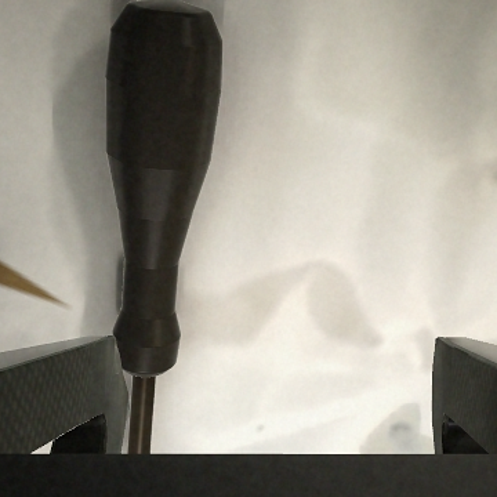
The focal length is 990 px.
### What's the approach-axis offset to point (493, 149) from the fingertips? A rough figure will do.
10 cm

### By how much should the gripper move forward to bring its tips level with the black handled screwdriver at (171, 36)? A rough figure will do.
7 cm

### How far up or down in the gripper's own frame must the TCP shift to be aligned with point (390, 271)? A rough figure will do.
2 cm down

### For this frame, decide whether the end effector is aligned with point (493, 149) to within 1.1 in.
no

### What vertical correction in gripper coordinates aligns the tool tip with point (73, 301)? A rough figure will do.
3 cm down

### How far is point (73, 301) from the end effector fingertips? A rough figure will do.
11 cm

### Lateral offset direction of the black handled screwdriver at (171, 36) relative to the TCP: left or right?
left

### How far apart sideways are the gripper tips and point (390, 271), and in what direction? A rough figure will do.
2 cm to the right

